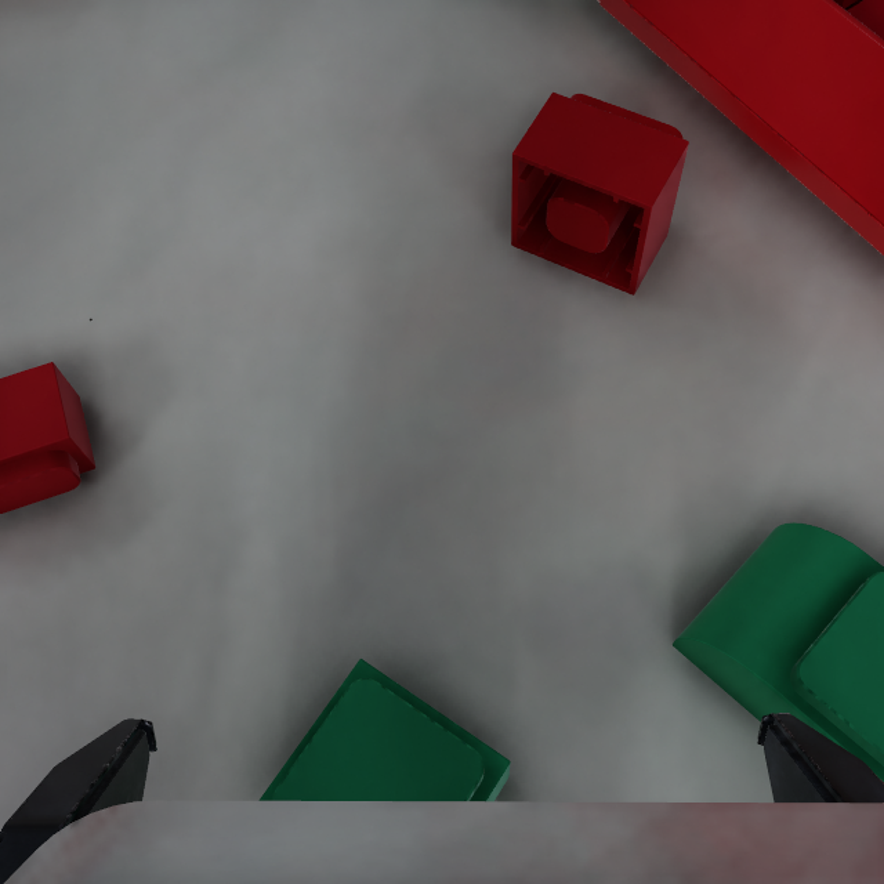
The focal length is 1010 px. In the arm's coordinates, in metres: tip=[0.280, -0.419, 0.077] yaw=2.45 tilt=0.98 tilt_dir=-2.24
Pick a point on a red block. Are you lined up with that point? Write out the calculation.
Red block: pixel (578, 170)
Going straight down, the gripper lands at: (454, 767)
Error right in the image ≈ 0.026 m
Error up in the image ≈ 0.114 m
Image right, in the arm's axes = (cos(yaw), sin(yaw)) = (cos(2.45), sin(2.45)) = (-0.770, 0.638)
Image up, in the arm's axes = (-sin(yaw), cos(yaw)) = (-0.638, -0.770)
Move = error right * image right + error up * image up = 0.026 * (-0.770, 0.638) + 0.114 * (-0.638, -0.770) = (-0.093, -0.071) m
New position = tip + move = (0.280, -0.419) + (-0.093, -0.071) = (0.187, -0.490) m
Length of the move = sqrt((-0.093)^2 + (-0.071)^2) = 0.117 m
Lined up (within 0.02 m)? 0.117 >= 0.02, so no
